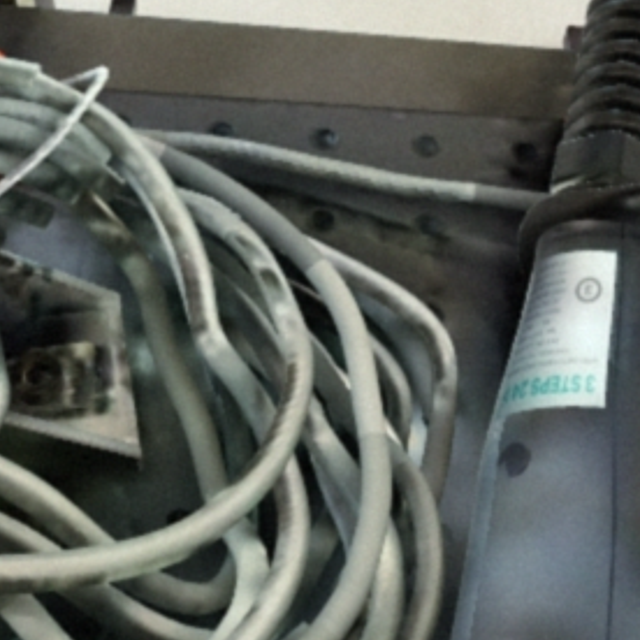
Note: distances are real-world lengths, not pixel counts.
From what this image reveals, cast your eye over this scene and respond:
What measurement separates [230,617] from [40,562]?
42 millimetres

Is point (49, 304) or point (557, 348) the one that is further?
point (49, 304)

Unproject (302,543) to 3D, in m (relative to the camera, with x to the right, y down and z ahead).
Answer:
(-0.003, 0.038, 0.202)

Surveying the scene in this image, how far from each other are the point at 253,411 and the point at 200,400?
0.02 m

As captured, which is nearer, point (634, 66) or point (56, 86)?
point (56, 86)

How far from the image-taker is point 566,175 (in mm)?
253

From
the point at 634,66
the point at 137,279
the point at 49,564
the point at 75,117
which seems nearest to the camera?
the point at 49,564

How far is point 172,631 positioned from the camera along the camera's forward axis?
197 mm

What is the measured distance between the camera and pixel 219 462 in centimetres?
22.7

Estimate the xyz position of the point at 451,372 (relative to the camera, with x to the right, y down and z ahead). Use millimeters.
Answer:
(27, 11, 243)

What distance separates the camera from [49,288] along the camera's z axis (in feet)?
0.79

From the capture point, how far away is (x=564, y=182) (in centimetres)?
25.2

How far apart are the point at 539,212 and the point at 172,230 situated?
3.07 inches

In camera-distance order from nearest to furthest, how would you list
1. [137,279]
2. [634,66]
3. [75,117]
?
1. [75,117]
2. [137,279]
3. [634,66]

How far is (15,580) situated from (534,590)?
0.275 ft

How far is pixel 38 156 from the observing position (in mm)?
208

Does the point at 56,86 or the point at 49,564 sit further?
the point at 56,86

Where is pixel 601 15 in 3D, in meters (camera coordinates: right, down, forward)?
(0.070, -0.076, 0.284)

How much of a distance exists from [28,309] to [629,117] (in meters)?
0.14

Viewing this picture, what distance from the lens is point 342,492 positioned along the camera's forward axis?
0.21 m

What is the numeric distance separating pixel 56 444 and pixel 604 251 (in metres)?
0.11

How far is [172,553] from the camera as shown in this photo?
176 millimetres

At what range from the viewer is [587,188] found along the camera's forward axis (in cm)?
24.3
